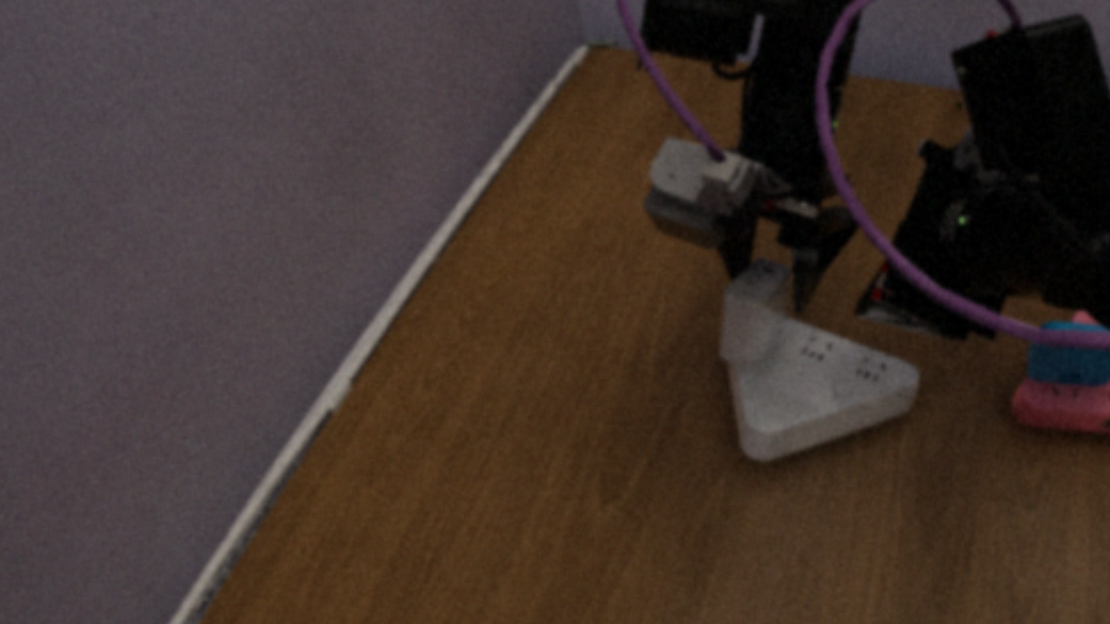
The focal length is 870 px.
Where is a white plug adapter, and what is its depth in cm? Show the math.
Position in the image: (754, 291)
Endpoints: (747, 367), (760, 258)
Apparent size = √((760 − 747)² + (367 − 258)²) = 110 px
Actual size ≈ 7.5 cm
Depth = focal length × actual size ÷ apparent size = 870 × 7.5 ÷ 110 = 59.3 cm
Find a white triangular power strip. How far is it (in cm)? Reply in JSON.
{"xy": [798, 408], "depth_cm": 55.4}
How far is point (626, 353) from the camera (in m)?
0.66
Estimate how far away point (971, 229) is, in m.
0.41
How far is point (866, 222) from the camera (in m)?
0.29
